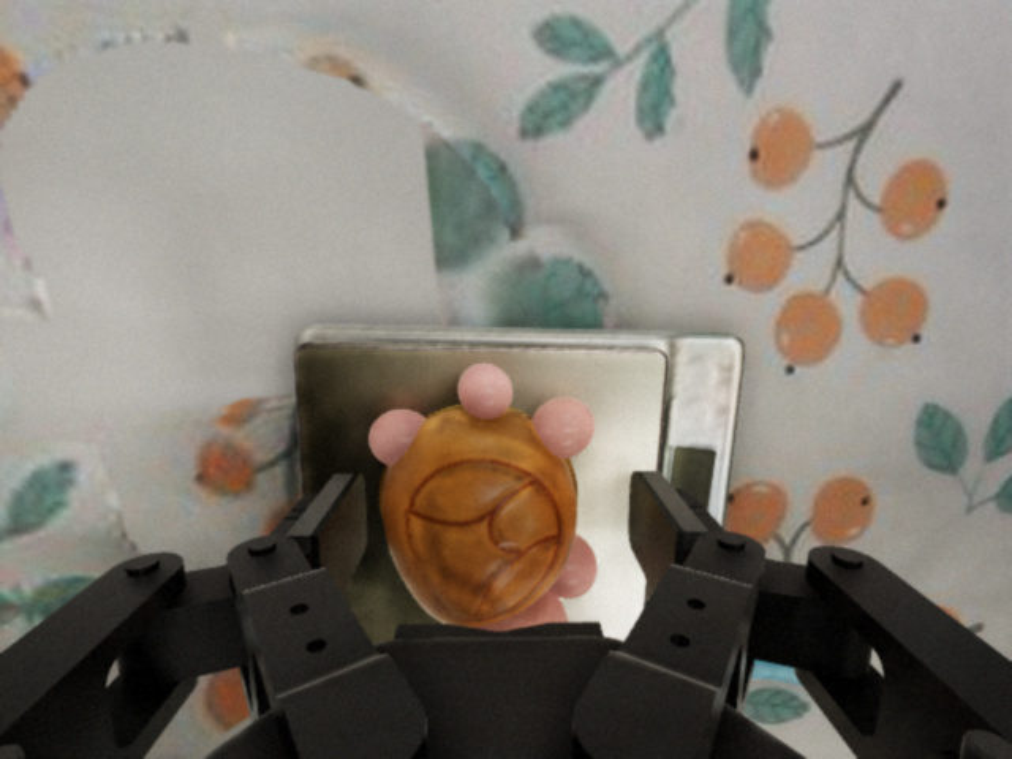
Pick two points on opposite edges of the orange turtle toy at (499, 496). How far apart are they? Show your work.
Real size ~ 4.9 cm
Opposite edges: (379, 499), (576, 495)
Size in pixels = sqrt((576 - 379)**2 + (499 - 495)**2) = 197 px
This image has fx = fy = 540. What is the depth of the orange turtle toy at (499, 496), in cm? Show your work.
Distance = focal length * real size / size in pixels = 540 * 4.9 / 197 = 13.4 cm
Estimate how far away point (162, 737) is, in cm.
18.5
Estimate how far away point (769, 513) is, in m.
0.175
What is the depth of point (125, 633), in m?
0.082
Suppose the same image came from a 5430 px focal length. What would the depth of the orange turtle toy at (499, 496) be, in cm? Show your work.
Distance = focal length * real size / size in pixels = 5430 * 4.9 / 197 = 135.1 cm
